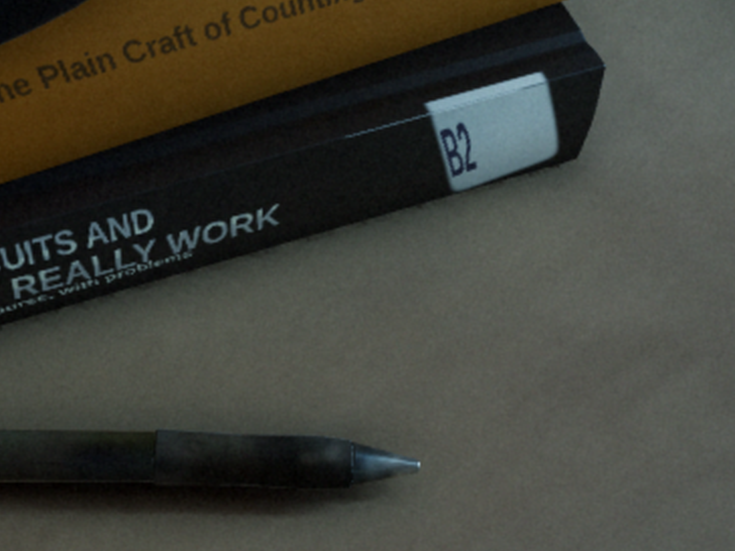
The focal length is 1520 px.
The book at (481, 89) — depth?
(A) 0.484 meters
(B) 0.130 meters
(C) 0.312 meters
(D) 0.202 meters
C

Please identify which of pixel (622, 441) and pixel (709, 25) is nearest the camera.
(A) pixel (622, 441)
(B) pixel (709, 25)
A

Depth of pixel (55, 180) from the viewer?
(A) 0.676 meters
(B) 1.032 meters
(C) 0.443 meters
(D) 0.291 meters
D

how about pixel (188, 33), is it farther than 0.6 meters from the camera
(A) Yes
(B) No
B

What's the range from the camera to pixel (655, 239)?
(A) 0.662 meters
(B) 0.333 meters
B

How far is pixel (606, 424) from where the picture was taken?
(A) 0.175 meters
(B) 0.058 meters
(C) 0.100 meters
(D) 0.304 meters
D

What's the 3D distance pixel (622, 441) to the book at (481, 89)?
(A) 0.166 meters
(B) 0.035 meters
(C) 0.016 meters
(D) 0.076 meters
D

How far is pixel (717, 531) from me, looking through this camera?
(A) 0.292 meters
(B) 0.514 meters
A

